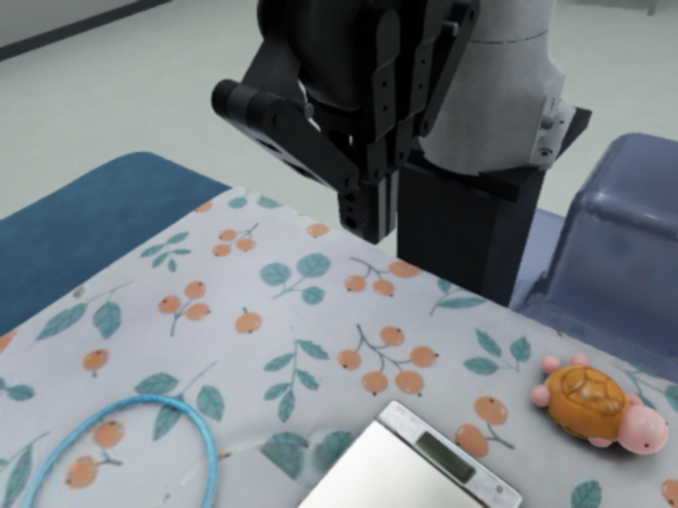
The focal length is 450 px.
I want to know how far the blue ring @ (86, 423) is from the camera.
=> The blue ring @ (86, 423) appears at a camera distance of 34.6 cm.
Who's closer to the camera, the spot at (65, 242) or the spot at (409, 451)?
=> Comparing the spot at (65, 242) with the spot at (409, 451), the nearer to the camera is the spot at (409, 451).
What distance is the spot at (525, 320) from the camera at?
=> The distance from the camera to the spot at (525, 320) comes out to 38.6 cm.
